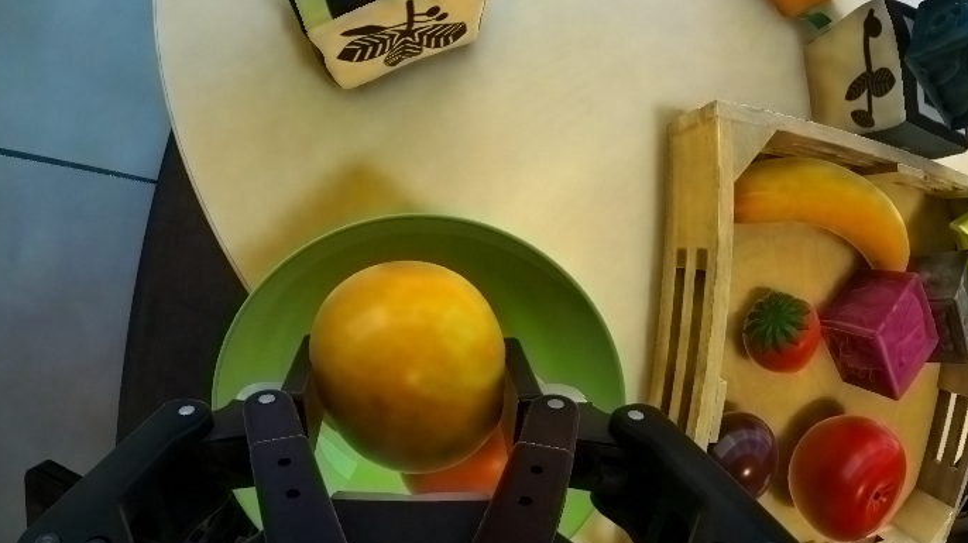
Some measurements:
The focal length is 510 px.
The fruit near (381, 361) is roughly 0.051 m across.
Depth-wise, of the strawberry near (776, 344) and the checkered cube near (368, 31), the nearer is the checkered cube.
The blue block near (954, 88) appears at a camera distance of 0.138 m.
